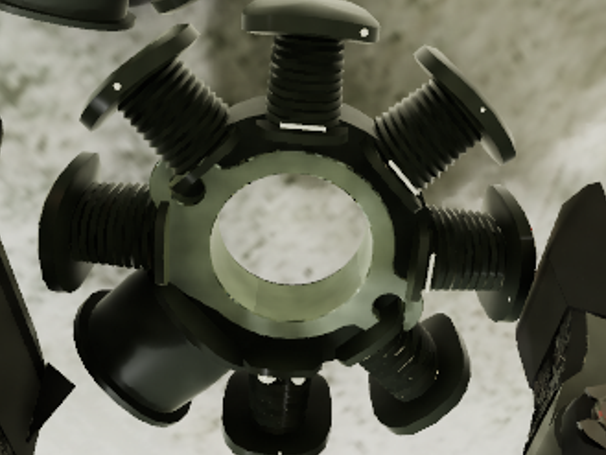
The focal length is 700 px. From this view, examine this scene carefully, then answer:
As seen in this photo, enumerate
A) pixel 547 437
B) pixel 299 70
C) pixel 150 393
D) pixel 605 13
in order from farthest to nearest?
pixel 605 13, pixel 150 393, pixel 299 70, pixel 547 437

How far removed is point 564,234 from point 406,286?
0.030 meters

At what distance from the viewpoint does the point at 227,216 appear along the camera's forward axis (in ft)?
0.604

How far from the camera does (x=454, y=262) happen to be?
121 mm

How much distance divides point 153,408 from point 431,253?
0.193 feet

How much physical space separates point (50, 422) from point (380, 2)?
0.497 ft

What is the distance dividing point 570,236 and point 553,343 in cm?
1.7

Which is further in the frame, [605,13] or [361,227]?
[361,227]

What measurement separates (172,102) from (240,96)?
62 mm

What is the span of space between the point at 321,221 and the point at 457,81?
83mm

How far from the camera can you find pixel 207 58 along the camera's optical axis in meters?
0.167

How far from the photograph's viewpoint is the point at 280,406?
134 millimetres

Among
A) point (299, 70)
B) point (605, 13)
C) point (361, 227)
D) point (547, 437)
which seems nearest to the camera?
point (547, 437)

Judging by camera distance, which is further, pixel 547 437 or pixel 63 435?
pixel 63 435

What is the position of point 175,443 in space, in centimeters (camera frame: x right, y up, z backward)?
(-3.8, -6.5, -21.5)

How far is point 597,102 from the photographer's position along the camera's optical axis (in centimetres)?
17.2

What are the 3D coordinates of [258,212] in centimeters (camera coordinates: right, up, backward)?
(-1.1, 0.4, -18.4)

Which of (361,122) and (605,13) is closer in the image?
(361,122)

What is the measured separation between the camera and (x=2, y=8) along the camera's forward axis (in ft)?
0.446

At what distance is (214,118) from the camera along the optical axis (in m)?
0.116

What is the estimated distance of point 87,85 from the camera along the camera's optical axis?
6.69 inches

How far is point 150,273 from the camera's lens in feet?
0.414

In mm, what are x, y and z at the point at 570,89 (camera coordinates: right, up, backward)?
(66, 34, -171)
